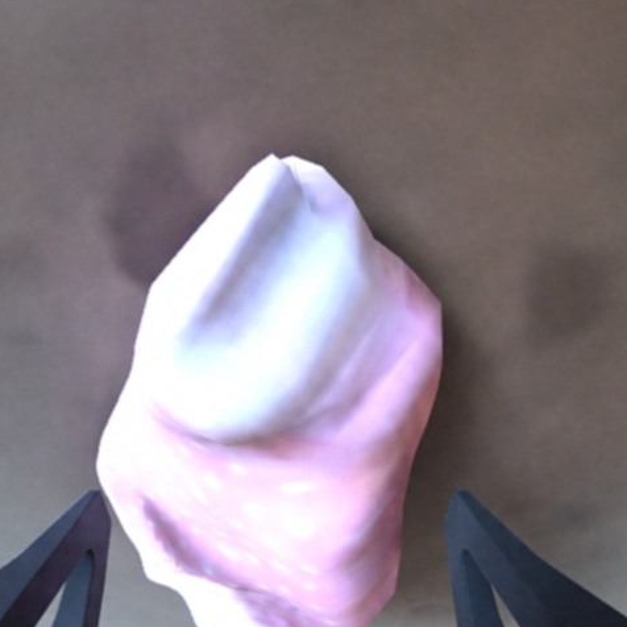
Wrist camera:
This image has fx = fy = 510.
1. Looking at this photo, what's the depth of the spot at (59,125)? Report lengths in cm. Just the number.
7.8
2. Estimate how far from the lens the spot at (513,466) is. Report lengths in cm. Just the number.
15.5
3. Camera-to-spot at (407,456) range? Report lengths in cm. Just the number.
9.7
